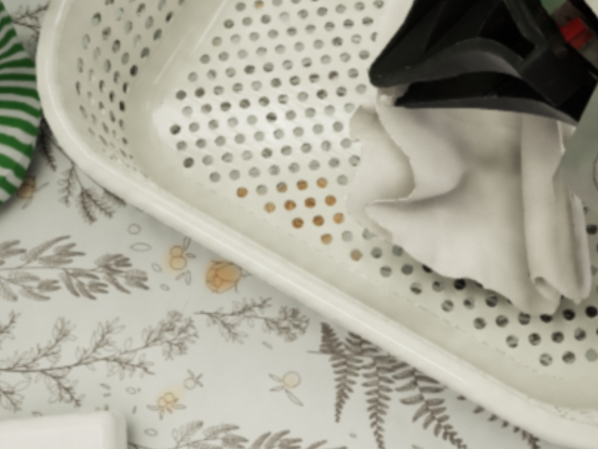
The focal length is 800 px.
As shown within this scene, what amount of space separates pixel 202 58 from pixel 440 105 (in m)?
0.181

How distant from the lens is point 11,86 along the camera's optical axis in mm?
440

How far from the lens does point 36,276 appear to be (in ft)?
1.447

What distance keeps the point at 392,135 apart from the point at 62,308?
20.6 cm

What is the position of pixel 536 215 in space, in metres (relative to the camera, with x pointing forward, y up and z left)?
(0.372, 0.004, -0.110)

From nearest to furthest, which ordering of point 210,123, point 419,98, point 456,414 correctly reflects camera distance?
point 419,98 < point 456,414 < point 210,123

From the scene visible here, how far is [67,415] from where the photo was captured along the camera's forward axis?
15.38 inches

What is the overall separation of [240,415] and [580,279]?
0.179m

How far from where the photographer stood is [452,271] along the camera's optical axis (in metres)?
0.374

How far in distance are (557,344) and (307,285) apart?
0.146 m

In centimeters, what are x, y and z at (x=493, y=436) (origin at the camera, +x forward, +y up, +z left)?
(39.4, -10.3, -9.4)

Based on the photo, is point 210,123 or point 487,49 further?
point 210,123

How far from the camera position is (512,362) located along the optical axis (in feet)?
1.311

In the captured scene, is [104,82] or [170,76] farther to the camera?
[170,76]

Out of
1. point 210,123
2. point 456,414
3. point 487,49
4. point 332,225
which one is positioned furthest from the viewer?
point 210,123

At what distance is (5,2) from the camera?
493mm

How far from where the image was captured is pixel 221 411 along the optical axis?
1.347 feet

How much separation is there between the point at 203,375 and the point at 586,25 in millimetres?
263

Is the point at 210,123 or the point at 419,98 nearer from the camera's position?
the point at 419,98

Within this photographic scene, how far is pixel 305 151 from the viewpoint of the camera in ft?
1.458

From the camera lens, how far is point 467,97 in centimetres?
32.0

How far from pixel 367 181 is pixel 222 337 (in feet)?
0.407

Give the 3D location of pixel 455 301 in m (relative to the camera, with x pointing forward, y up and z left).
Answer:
(0.410, -0.039, -0.079)
